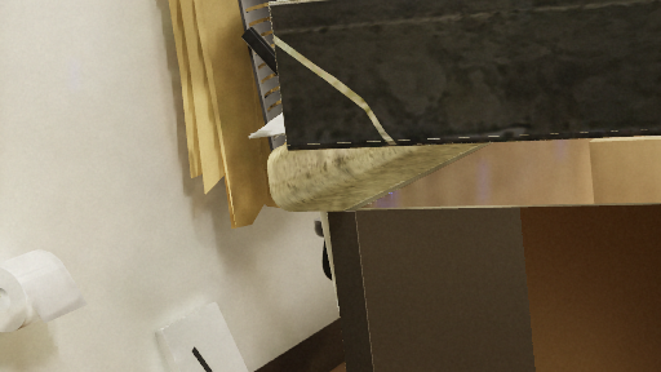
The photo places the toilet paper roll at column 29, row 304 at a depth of 2.14m.
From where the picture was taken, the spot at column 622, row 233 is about 0.73m away.
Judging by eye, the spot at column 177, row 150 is 2.70m from the camera.
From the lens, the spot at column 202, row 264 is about 2.76m away.
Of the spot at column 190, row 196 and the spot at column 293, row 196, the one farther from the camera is the spot at column 190, row 196.
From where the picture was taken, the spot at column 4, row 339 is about 2.26m away.
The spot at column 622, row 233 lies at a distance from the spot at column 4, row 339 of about 1.68m.
